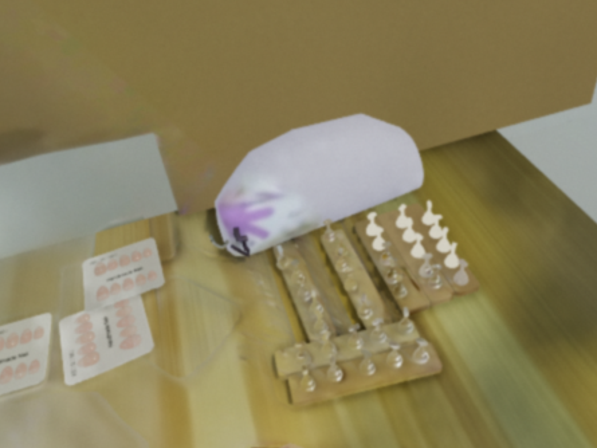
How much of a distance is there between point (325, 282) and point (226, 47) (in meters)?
0.225

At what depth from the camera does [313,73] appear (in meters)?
0.493

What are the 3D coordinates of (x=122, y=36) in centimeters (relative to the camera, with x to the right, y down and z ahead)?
(-14.5, -15.4, 42.5)

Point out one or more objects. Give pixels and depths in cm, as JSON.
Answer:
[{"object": "press-on nail card", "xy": [14, 350], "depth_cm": 45.6}, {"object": "nail holders", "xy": [409, 372], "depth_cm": 38.9}]

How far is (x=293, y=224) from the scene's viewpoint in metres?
0.479

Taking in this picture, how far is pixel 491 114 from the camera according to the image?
1.915 ft

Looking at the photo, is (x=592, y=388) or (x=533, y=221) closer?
(x=592, y=388)

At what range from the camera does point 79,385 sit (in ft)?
1.394

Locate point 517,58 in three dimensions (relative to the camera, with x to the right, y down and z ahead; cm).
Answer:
(22.8, -17.3, 54.5)

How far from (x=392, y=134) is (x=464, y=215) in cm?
10.6

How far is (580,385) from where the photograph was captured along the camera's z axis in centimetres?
37.5

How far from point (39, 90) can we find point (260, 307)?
263mm

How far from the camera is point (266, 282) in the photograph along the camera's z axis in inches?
18.85

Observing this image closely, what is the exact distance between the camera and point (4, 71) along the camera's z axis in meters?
0.418

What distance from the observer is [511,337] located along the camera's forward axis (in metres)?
0.408

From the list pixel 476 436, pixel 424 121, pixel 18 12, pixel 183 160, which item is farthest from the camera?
pixel 424 121

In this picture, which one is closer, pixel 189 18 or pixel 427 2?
pixel 189 18

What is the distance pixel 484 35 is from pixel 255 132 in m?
0.247
